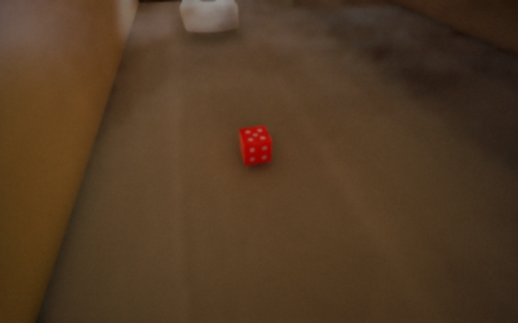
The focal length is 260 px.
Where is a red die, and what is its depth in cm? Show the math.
Position in the image: (249, 138)
Edge pixels: (253, 127), (258, 163)
Span in the image = √((258 - 253)² + (163 - 127)²) = 36 px
True span ≈ 2.1 cm
Depth = focal length · true span / span in the image = 260 · 2.1 / 36 = 15.2 cm
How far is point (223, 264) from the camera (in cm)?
10.7
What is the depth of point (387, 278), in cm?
10.4
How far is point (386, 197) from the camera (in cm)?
13.4
